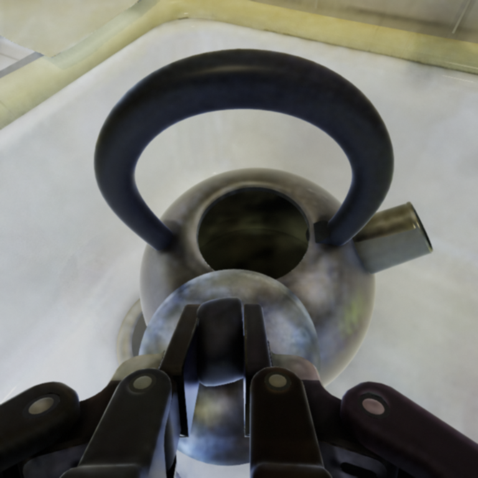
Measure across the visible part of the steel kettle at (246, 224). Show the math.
Actual size ~ 15.6 cm
Edges: (141, 262), (393, 173)
Apparent size = sqrt((393 - 141)**2 + (262 - 173)**2) = 267 px
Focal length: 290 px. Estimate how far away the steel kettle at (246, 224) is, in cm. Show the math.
Depth = focal length * actual size / apparent size = 290 * 15.6 / 267 = 16.9 cm
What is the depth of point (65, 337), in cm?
28.3
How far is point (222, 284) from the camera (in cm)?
13.7
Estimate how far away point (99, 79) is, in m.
0.24
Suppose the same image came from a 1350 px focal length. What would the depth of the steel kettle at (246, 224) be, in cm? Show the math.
Depth = focal length * actual size / apparent size = 1350 * 15.6 / 267 = 78.9 cm
